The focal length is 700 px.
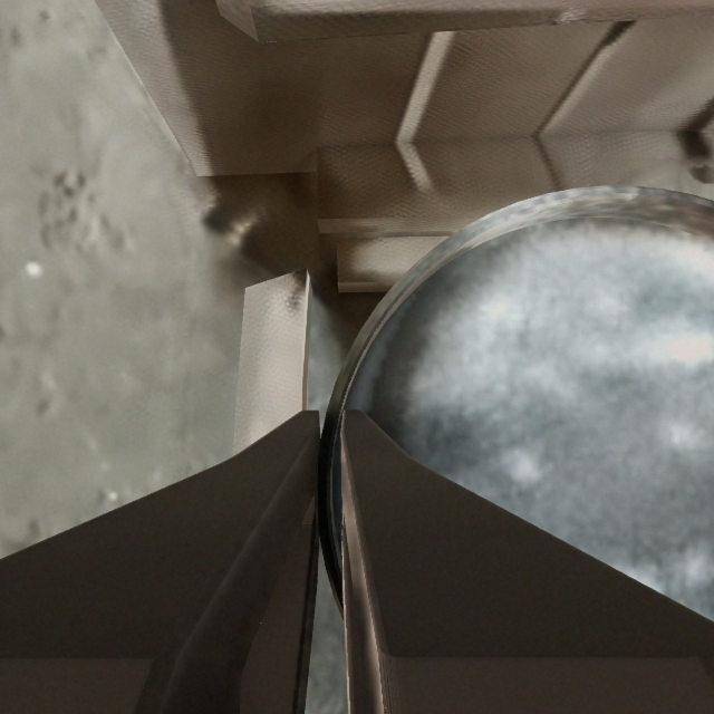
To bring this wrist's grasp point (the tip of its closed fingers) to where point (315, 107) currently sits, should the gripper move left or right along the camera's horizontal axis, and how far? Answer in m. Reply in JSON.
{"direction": "left", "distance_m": 0.027}

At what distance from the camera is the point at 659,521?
0.11 m

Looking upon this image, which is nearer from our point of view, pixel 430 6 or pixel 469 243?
pixel 469 243

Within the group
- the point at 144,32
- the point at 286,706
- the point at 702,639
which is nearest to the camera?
the point at 702,639

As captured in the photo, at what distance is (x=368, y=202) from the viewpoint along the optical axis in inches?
22.65

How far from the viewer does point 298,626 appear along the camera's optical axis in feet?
0.29

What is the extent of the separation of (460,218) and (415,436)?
487 mm

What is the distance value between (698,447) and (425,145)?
50.4 cm

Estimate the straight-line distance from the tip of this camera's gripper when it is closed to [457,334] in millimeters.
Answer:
28

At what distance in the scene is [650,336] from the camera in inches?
4.57

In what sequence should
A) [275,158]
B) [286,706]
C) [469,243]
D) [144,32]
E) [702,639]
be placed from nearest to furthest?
[702,639] → [286,706] → [469,243] → [144,32] → [275,158]

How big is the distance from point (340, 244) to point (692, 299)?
515 millimetres

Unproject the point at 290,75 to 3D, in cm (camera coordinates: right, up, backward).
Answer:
(-4.4, 18.9, -47.0)

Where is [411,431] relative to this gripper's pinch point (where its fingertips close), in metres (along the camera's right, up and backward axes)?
(0.013, 0.002, -0.004)

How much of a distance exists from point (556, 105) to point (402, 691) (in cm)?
56.1

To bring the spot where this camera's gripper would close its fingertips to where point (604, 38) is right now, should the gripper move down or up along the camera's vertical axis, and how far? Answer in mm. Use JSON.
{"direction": "up", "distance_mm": 218}

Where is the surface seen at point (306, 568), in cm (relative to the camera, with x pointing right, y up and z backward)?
(-0.7, -2.8, -9.3)

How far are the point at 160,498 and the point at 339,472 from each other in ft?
0.18

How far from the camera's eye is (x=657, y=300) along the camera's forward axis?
0.383ft

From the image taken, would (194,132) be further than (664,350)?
Yes

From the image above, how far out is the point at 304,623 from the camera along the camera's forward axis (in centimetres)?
8.9

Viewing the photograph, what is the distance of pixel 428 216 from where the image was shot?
574mm

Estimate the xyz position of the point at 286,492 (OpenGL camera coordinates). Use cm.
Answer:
(-0.7, -1.3, -6.9)

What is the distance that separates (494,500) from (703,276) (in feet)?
0.17

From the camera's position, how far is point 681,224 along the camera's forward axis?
116 millimetres

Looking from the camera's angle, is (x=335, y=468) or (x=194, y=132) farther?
(x=194, y=132)

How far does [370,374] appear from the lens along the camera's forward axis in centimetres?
11.6
